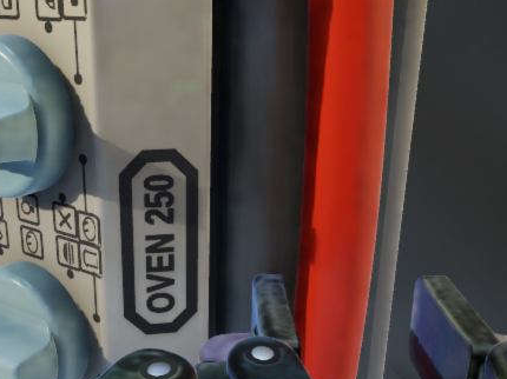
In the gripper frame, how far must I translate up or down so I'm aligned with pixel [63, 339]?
down by 12 millimetres
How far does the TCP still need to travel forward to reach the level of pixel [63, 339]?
7 millimetres
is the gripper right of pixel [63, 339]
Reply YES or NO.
YES
